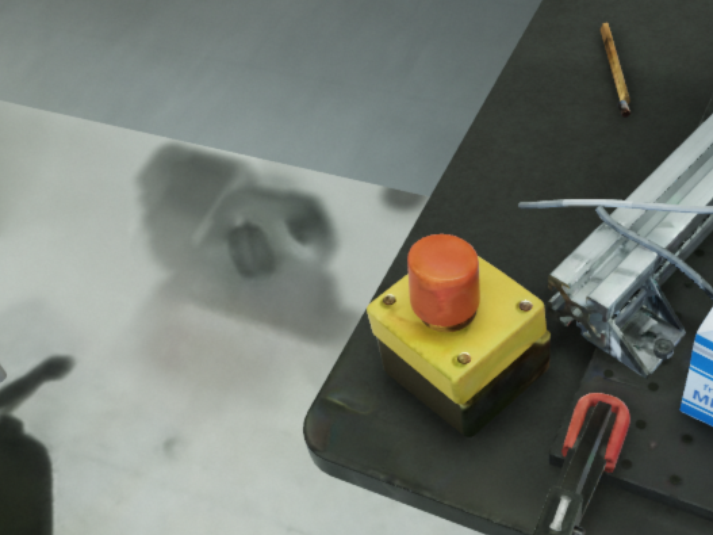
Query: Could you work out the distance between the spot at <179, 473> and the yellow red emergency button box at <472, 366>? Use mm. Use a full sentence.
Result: Taking depth into account, the spot at <179, 473> and the yellow red emergency button box at <472, 366> are 941 mm apart.
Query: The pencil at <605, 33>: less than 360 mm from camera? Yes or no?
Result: No
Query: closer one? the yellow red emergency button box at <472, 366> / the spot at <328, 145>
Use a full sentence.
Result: Between the spot at <328, 145> and the yellow red emergency button box at <472, 366>, the nearer to the camera turns out to be the yellow red emergency button box at <472, 366>.
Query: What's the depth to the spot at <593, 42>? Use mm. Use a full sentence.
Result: The camera is separated from the spot at <593, 42> by 775 mm.
